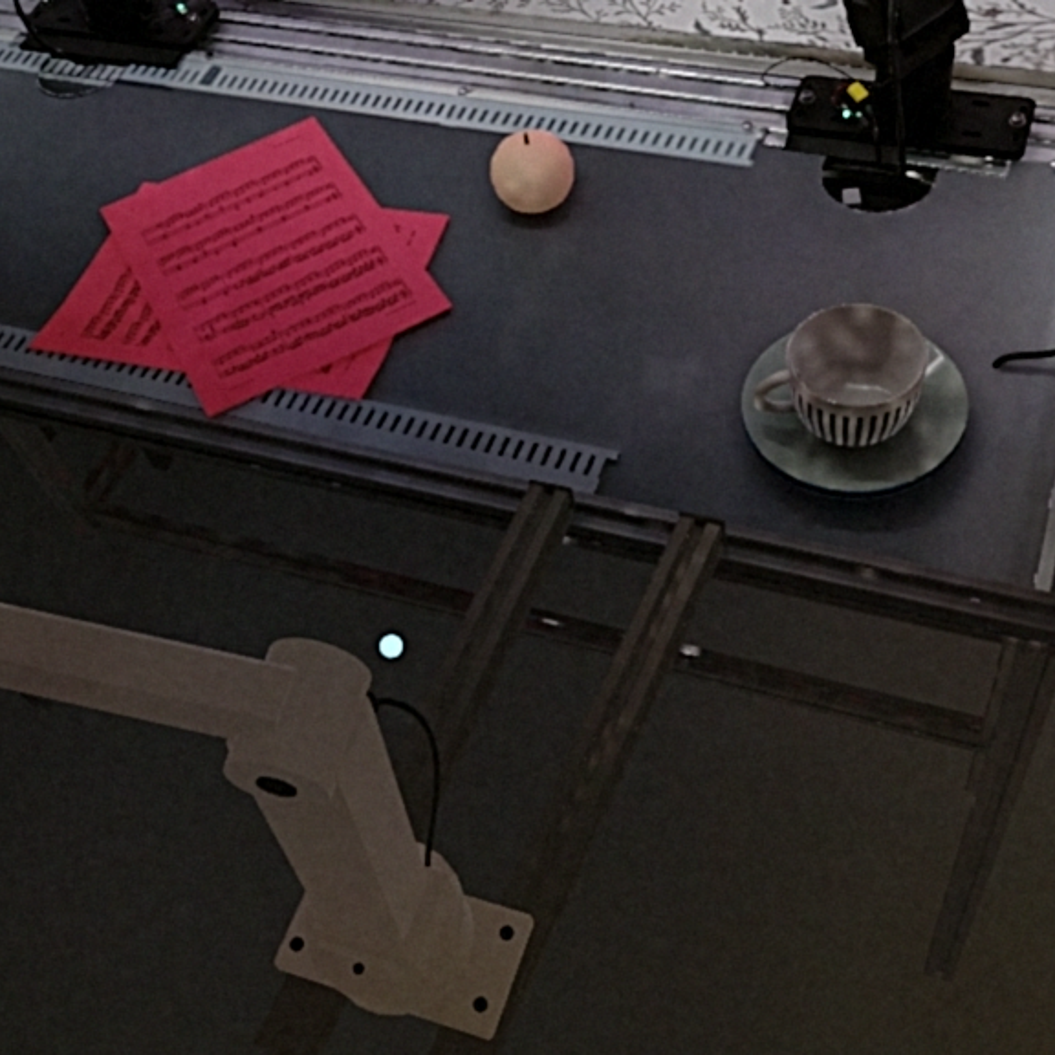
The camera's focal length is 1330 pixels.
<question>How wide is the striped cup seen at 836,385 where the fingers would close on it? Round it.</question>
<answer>Roughly 4 in.</answer>
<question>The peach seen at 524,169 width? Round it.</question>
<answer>About 3 in across.</answer>
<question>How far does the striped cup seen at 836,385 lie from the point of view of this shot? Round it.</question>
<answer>Around 38 in.</answer>
